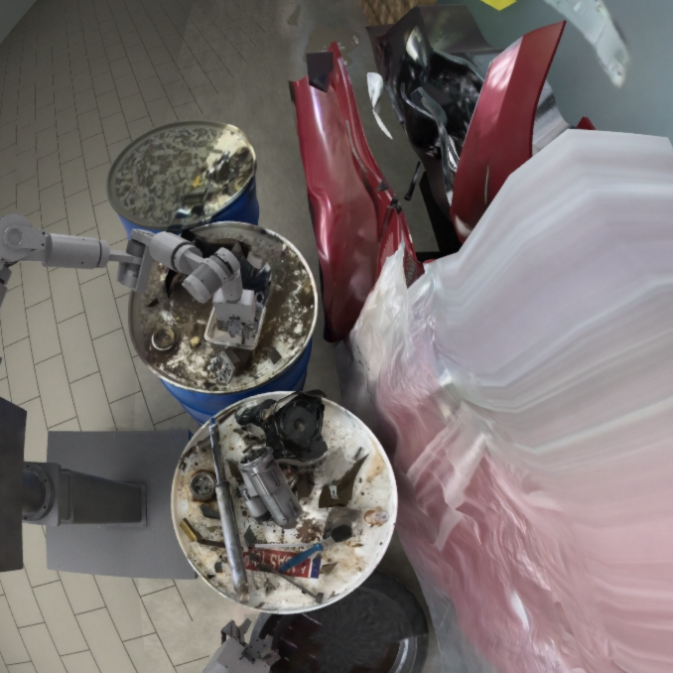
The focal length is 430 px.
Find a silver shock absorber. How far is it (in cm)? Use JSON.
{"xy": [241, 582], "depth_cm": 92.7}
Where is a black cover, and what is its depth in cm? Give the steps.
Position in the image: (300, 435)
Edges: (280, 399), (281, 461)
Size in the image = sqrt((281 - 280)^2 + (461 - 399)^2) = 62 px
True size: about 15.9 cm
Distance = focal length * true size / size in the image = 430 * 15.9 / 62 = 110.3 cm
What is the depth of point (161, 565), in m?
1.34
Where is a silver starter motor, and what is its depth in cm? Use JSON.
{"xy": [275, 493], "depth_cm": 96.0}
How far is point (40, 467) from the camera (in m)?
0.85
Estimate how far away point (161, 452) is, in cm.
151.9
